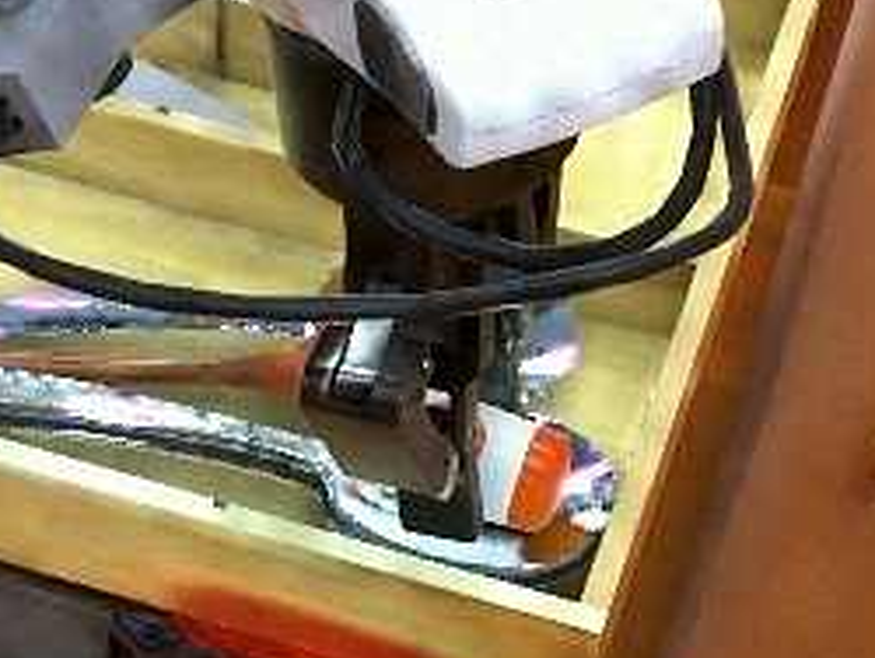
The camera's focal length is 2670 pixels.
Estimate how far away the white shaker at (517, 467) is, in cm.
72.4
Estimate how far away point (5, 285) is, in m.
0.83
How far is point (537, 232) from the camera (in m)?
0.70
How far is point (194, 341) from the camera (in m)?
0.81
